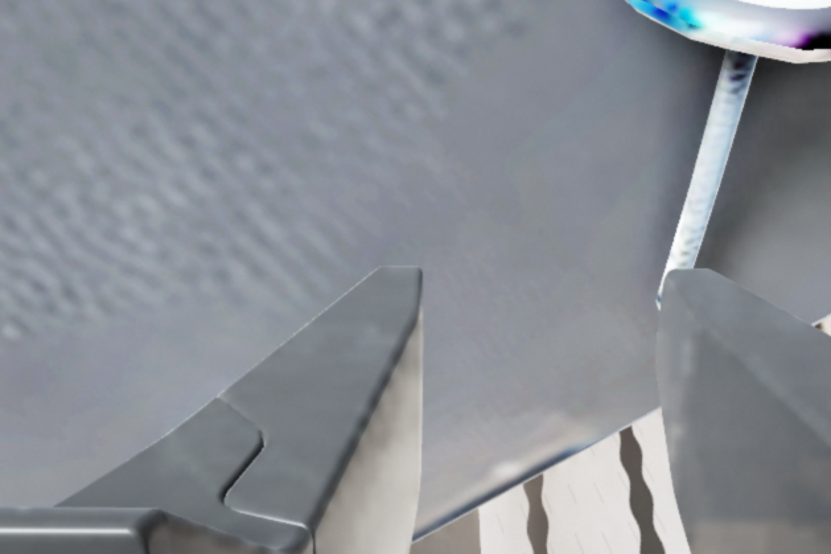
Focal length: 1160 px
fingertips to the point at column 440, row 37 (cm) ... 5.6
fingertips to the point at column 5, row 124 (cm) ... 8.7
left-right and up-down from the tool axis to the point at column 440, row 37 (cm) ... 1.0 left, then 1.2 up
